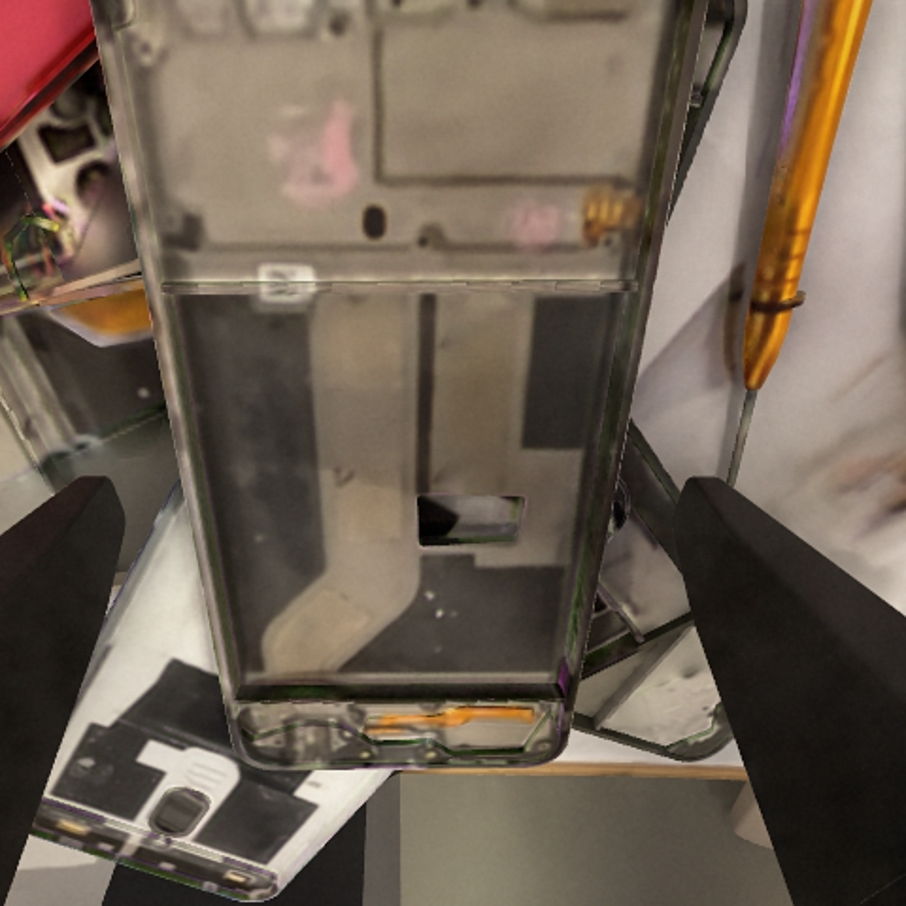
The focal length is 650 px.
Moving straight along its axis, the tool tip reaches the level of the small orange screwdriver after 0.046 m.
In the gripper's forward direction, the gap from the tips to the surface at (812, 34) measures 0.051 m.
